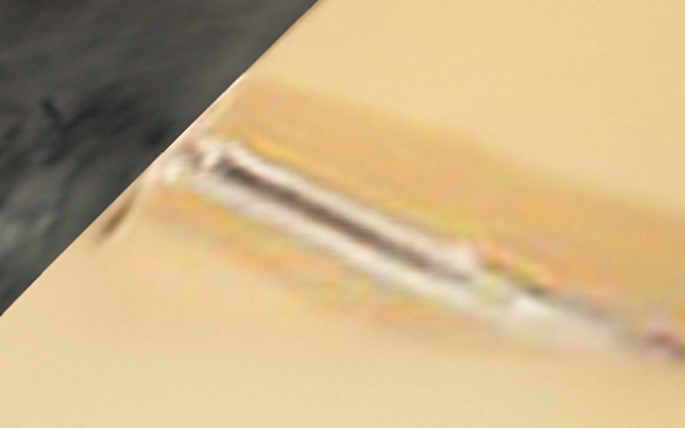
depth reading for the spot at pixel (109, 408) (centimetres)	79.2
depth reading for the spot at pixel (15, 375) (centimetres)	81.2
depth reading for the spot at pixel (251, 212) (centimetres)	85.7
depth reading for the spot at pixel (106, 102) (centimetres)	139.9
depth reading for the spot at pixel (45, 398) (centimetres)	80.1
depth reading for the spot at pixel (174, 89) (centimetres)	139.7
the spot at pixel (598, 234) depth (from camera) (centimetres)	81.9
